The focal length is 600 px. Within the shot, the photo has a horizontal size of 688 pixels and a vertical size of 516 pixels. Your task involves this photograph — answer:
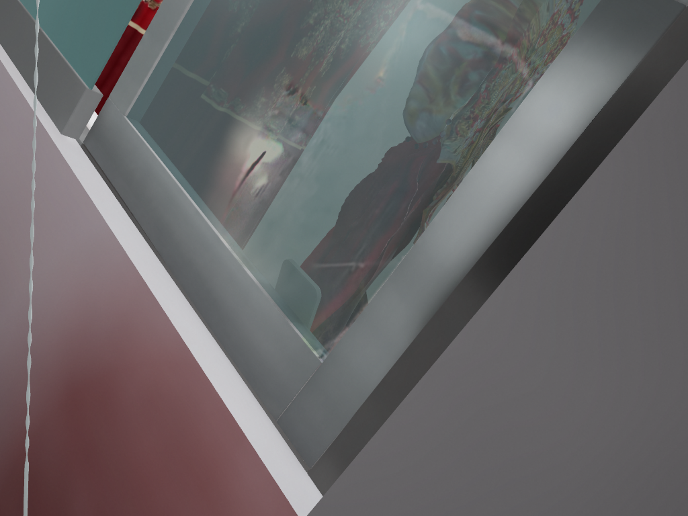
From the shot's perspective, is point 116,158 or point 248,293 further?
point 116,158

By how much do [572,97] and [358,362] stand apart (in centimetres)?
36.0

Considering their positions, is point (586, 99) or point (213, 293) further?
point (213, 293)

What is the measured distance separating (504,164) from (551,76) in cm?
9.8

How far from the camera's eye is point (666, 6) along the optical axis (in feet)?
1.827

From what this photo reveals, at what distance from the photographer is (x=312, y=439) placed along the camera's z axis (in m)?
0.705

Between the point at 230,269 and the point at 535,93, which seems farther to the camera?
the point at 230,269

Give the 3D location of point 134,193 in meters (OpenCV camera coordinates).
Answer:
(-0.343, -0.106, 0.986)

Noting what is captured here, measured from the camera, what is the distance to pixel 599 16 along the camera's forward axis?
59.1cm

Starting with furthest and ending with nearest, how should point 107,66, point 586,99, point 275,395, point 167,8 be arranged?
1. point 107,66
2. point 167,8
3. point 275,395
4. point 586,99

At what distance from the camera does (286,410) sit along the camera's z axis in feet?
2.405

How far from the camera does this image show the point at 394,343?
66.7 centimetres

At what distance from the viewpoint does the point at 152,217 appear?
3.104ft

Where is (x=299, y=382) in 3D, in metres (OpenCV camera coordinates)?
(-0.054, 0.151, 0.729)

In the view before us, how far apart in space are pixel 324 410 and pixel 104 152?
0.643 m

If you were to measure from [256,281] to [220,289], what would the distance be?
0.063 meters

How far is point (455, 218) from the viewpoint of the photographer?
25.57 inches

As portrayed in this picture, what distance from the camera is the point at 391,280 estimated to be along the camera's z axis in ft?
2.241

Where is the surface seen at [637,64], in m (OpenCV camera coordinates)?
(0.274, -0.181, 0.564)

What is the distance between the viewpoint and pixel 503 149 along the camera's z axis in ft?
2.062

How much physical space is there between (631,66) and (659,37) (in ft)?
0.108

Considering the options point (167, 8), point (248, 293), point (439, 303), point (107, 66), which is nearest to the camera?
point (439, 303)

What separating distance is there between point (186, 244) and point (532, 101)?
52.3cm
